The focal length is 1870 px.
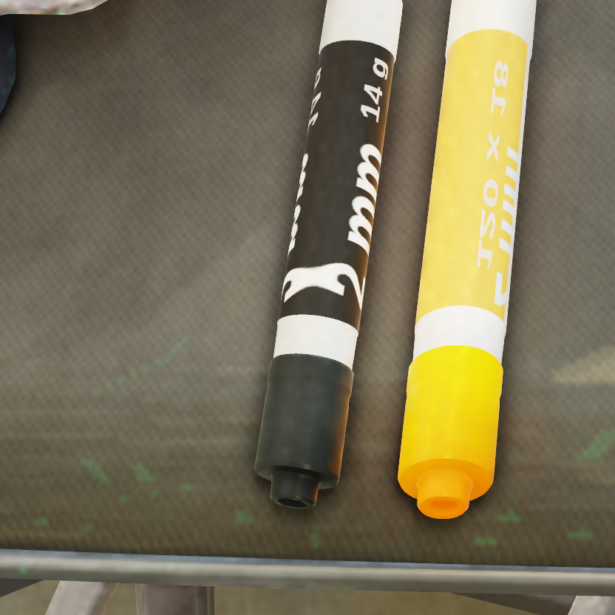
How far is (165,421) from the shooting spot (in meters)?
0.37

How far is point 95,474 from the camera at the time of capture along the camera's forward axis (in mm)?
370

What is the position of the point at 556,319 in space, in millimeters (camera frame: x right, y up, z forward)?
(50, -2, 378)

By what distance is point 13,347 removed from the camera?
0.38 m

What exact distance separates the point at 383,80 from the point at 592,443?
0.294 feet

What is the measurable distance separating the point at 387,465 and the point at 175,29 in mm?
118

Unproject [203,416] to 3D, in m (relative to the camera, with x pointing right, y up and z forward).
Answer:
(-0.021, -0.022, 0.370)

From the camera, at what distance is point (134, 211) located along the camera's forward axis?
397 mm

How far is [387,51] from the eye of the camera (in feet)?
1.31

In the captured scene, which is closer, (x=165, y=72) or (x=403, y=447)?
(x=403, y=447)

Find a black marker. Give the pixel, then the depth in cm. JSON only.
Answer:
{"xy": [315, 354], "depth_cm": 36.0}

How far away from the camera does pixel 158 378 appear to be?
374 millimetres

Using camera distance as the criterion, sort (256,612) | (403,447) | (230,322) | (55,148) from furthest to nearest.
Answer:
(256,612) > (55,148) > (230,322) > (403,447)

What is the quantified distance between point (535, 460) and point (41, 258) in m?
0.11

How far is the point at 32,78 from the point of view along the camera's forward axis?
1.370 ft

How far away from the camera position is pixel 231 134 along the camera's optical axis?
406mm

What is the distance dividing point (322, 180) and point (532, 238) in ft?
0.15

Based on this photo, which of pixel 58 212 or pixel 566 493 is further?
pixel 58 212
